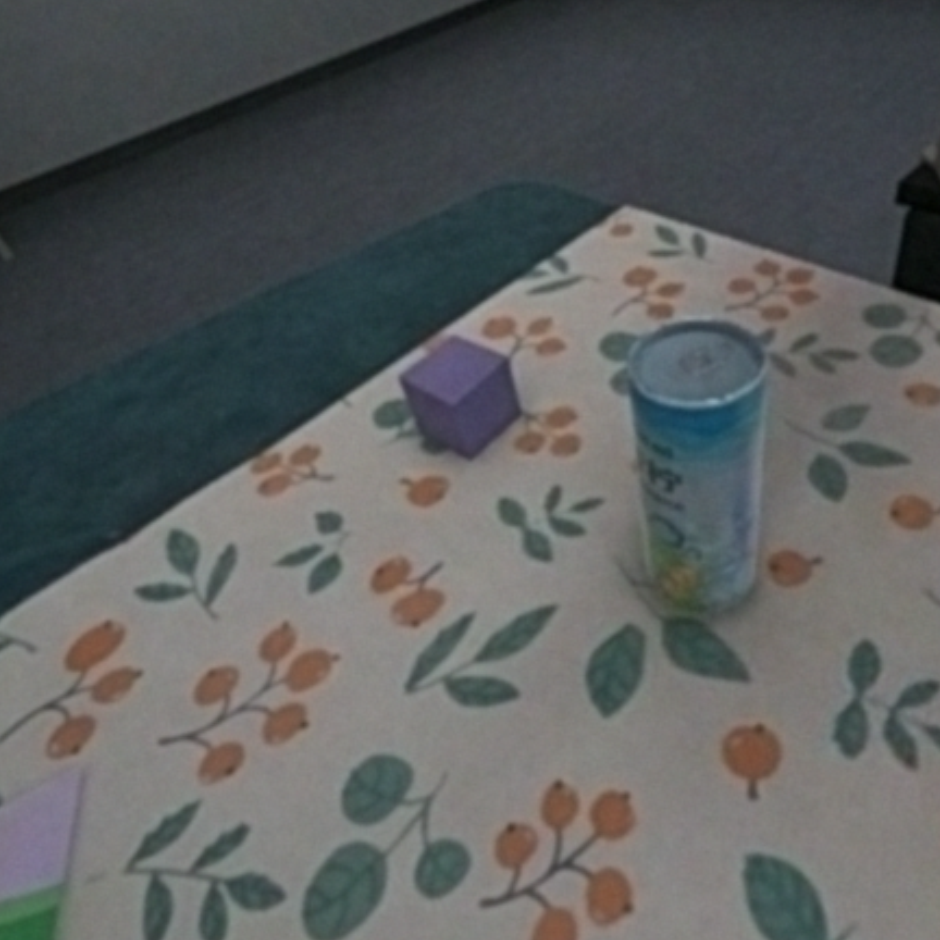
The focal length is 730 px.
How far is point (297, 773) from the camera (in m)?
0.336
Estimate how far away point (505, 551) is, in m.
0.414
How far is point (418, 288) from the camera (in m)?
0.639
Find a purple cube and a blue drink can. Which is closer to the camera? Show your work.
Purple cube: pixel (455, 375), depth ≈ 45.5 cm
Blue drink can: pixel (684, 486), depth ≈ 30.1 cm
Compare the depths: 30.1 < 45.5
Closer to the camera: blue drink can
